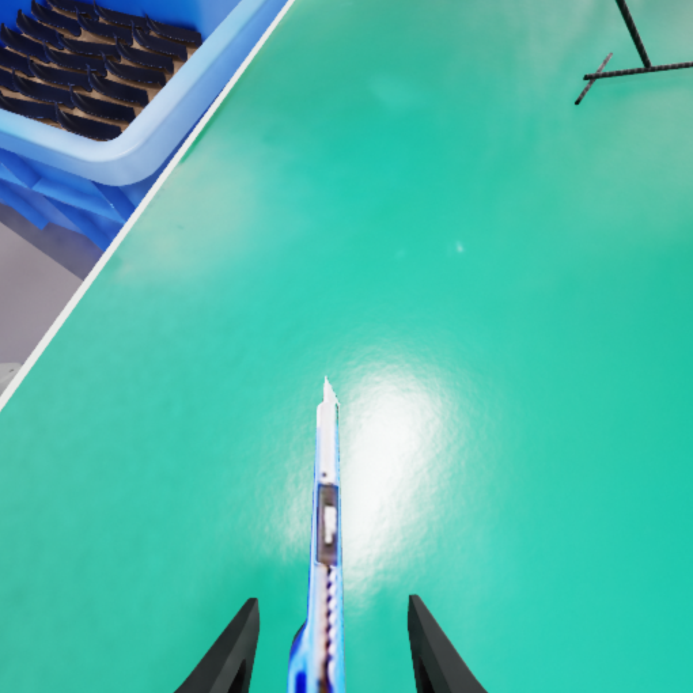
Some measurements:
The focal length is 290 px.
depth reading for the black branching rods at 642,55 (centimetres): 25.4
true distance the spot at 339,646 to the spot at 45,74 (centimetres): 78.1
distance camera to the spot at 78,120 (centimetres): 43.3
